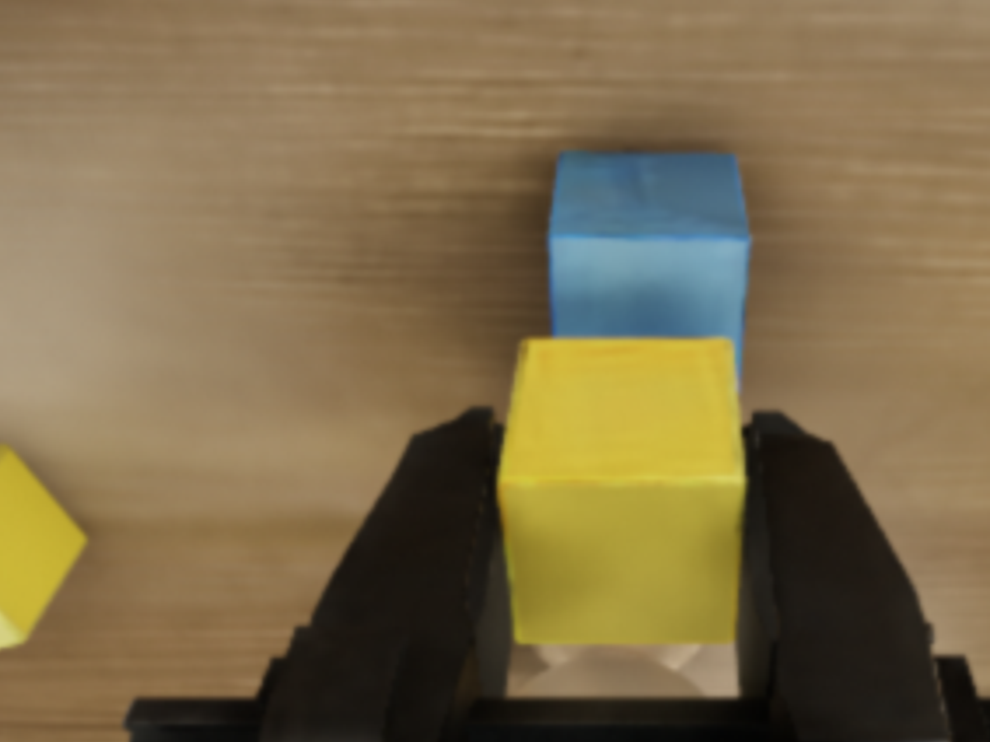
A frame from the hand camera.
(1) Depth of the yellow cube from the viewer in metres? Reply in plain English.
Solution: The camera sees the yellow cube at a depth of 0.121 metres.
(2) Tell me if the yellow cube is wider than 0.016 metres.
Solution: Yep.
